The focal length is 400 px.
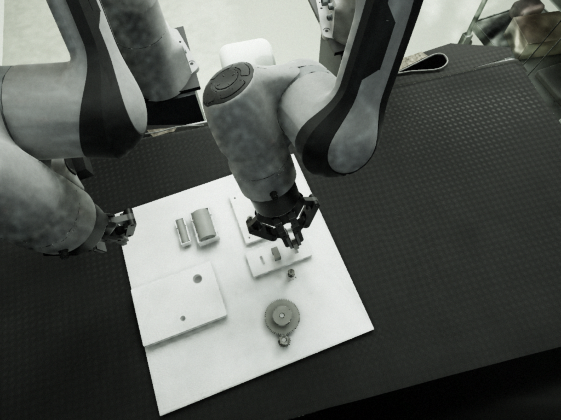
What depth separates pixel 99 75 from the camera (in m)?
0.364

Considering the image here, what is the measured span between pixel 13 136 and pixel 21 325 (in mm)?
489

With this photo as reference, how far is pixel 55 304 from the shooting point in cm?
72.7

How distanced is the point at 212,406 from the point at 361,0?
0.622 metres

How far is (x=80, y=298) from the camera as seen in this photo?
0.730 metres

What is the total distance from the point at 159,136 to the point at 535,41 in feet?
5.815

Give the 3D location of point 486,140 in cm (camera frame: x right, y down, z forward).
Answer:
(44.1, -14.9, 84.6)

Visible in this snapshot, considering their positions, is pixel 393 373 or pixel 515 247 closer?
pixel 393 373

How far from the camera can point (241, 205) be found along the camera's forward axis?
0.783 metres

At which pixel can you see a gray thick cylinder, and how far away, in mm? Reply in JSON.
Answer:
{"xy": [204, 223], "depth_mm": 743}

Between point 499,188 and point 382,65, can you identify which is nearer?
point 382,65

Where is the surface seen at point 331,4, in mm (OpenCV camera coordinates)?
(118, -479, 922)

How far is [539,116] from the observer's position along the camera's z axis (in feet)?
2.842

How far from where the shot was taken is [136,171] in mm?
837

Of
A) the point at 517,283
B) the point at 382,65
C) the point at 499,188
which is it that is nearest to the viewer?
the point at 382,65

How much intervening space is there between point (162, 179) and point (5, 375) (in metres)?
0.443

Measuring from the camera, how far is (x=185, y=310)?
697 millimetres

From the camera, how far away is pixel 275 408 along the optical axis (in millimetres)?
649

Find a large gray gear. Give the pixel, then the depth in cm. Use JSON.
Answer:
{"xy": [277, 308], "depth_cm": 68.7}
